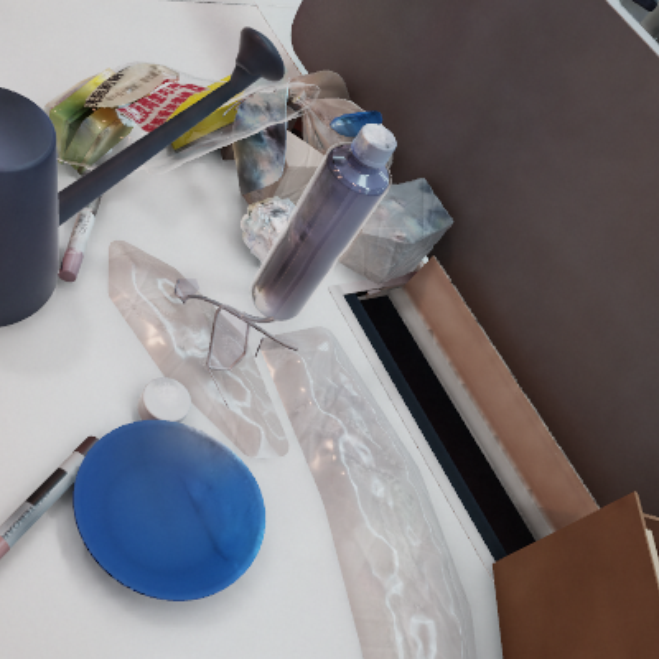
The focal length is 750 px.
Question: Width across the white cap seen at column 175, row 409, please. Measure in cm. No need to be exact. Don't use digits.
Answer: four centimetres

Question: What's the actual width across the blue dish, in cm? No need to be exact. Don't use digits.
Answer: sixteen centimetres

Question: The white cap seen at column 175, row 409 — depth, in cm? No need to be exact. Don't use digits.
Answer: sixty-five centimetres

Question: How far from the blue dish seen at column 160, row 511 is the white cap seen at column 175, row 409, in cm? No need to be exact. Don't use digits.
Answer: nine centimetres

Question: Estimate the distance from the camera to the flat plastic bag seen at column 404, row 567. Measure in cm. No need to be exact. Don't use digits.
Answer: sixty-four centimetres

